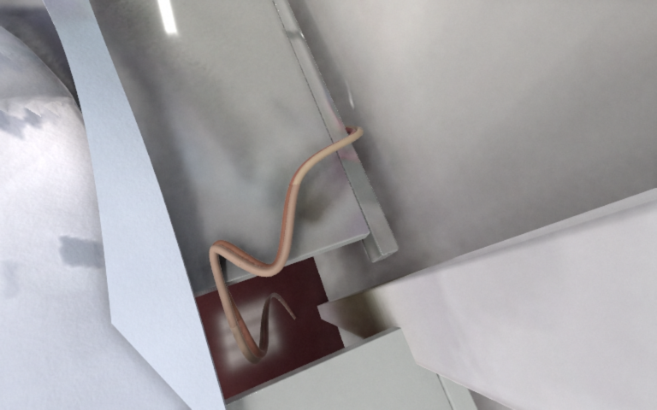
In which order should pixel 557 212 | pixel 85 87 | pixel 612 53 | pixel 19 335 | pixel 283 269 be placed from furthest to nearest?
1. pixel 283 269
2. pixel 85 87
3. pixel 19 335
4. pixel 557 212
5. pixel 612 53

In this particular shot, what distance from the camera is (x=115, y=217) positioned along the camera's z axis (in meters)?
0.115

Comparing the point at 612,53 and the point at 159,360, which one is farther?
the point at 159,360

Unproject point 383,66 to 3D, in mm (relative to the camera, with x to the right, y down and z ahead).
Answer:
(31, -79, 151)

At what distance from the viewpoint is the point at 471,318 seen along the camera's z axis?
75mm

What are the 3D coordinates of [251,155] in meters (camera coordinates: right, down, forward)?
(-0.046, -0.029, 0.159)

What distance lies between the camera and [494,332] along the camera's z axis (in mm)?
68

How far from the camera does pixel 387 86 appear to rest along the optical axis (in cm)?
15.4

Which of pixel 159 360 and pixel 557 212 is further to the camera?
pixel 159 360

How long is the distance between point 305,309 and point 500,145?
810 millimetres

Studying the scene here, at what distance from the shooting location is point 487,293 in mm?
66

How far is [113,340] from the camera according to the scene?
11.2cm

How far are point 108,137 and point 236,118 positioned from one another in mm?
67

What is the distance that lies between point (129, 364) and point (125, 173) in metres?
0.081

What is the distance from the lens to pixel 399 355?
13.1 cm

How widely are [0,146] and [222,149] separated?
0.096m

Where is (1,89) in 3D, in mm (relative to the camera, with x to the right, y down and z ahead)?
(-164, -58, 134)

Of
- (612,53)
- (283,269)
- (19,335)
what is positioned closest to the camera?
(612,53)

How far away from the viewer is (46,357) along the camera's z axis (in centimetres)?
10.4

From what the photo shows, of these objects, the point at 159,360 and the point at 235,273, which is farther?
the point at 235,273

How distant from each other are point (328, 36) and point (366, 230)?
0.163 metres

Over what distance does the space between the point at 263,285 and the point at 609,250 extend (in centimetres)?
86.5

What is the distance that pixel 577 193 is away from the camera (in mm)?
76
